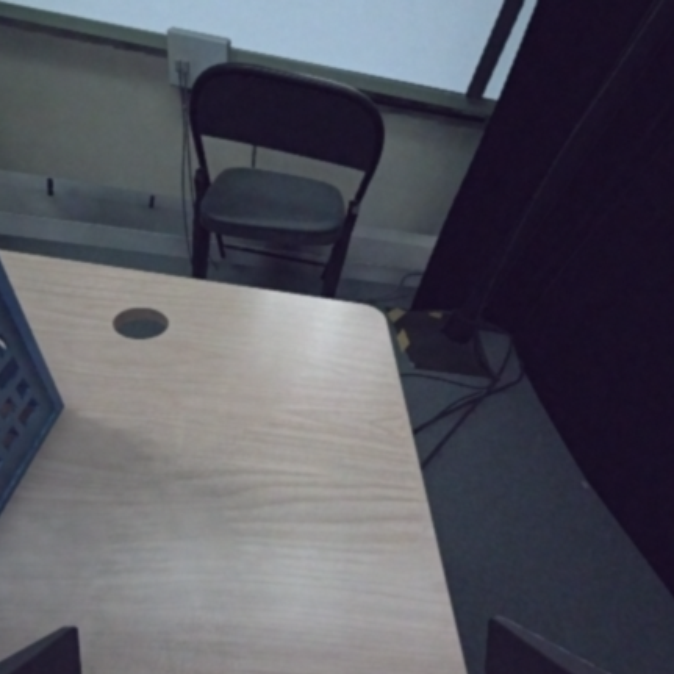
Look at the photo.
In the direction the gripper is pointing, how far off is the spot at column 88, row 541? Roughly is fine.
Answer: Approximately 14 centimeters.
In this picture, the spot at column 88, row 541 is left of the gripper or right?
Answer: Easy: left.
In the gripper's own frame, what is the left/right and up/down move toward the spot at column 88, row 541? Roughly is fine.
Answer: The gripper should go 12 centimeters to the left and 6 centimeters down.
